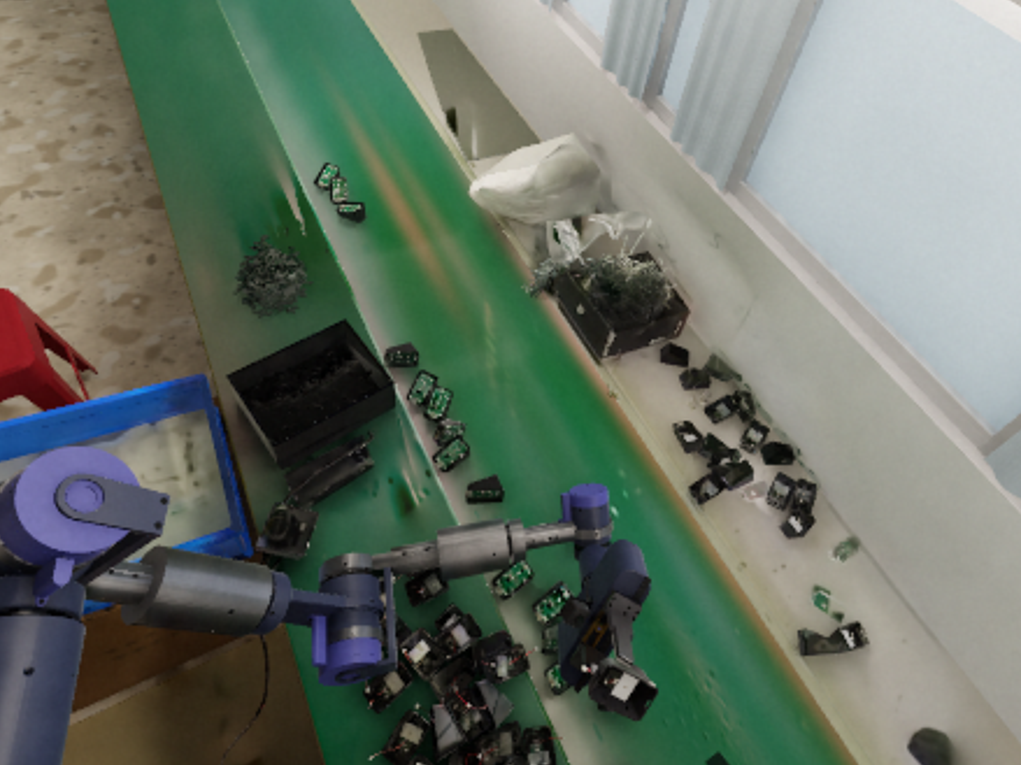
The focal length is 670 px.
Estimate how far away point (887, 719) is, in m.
1.10
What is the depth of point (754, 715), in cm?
105.9
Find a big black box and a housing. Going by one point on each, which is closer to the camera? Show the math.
Big black box: at (329, 373), depth ≈ 126.0 cm
Housing: at (615, 684), depth ≈ 70.8 cm
Depths: 70.8 < 126.0
Closer to the camera: housing
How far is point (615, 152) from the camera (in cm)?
164.7
